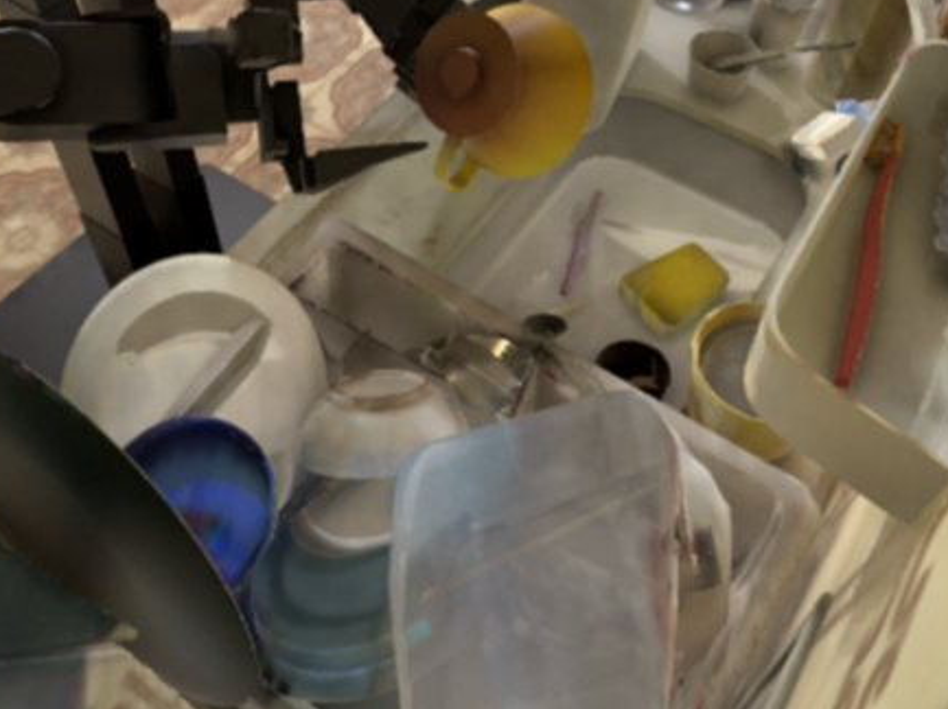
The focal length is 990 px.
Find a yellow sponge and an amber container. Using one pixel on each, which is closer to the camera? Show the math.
Yellow sponge: pixel (681, 289), depth ≈ 106.2 cm
Amber container: pixel (495, 88), depth ≈ 62.8 cm
Depths: 62.8 < 106.2
Closer to the camera: amber container
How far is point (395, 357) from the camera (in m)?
0.772
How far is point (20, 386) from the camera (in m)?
0.546
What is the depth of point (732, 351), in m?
0.808
